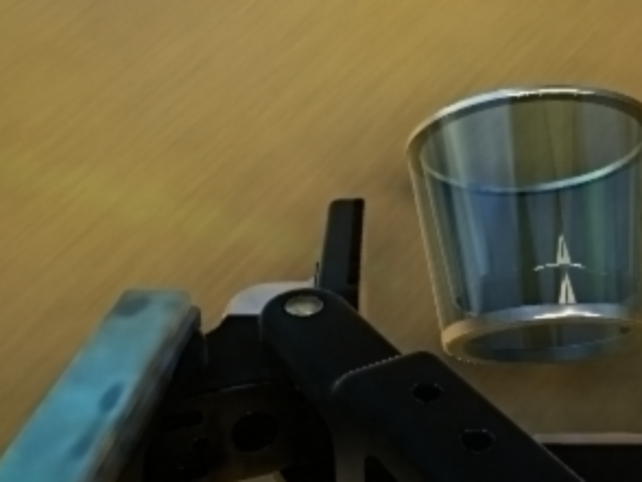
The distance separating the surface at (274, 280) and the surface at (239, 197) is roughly 2.2 centimeters.
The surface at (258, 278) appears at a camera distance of 19.9 centimeters.
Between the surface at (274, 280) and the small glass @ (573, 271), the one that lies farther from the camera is the surface at (274, 280).
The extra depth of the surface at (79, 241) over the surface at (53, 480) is 11.9 centimeters.
